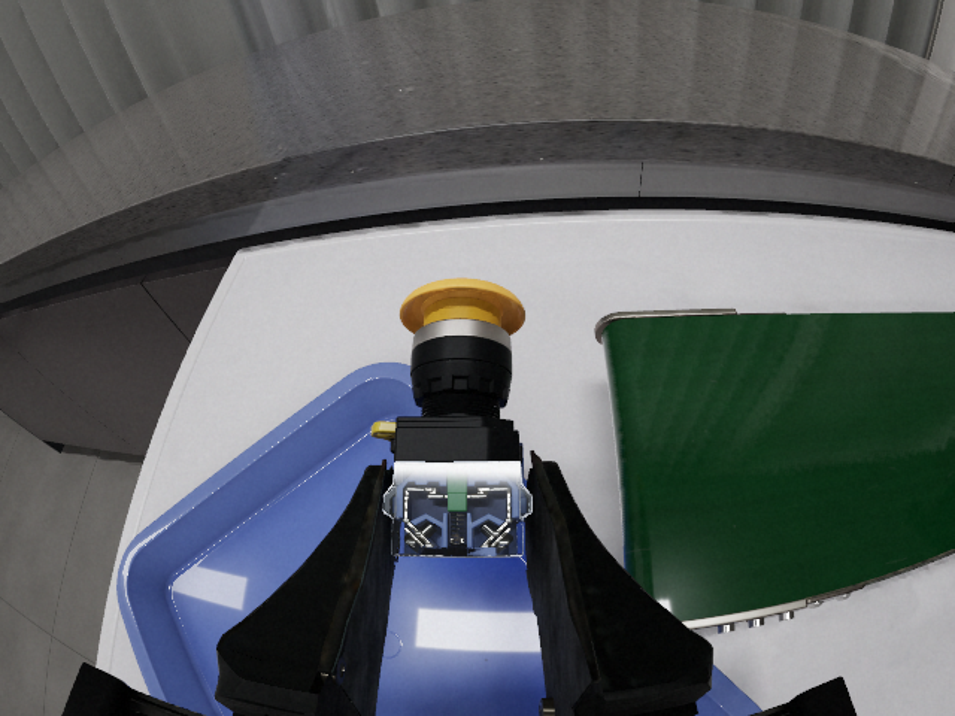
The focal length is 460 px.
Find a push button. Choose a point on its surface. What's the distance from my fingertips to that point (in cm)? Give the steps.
Where the fingertips would meet: at (459, 477), depth ≈ 12.1 cm
Push button: at (463, 497), depth ≈ 10.4 cm
Ahead = object depth − fingertip depth = 10.4 − 12.1 = -1.7 cm
Right of the fingertips ≈ 0.1 cm
Down from the fingertips ≈ 0.0 cm
Straight-line distance = √(ahead² + right² + down²) = √((-1.7)² + 0.1² + 0.0²) = 1.7 cm
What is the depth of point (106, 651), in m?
0.20
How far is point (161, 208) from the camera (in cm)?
36.4
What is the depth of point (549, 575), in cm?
9.3
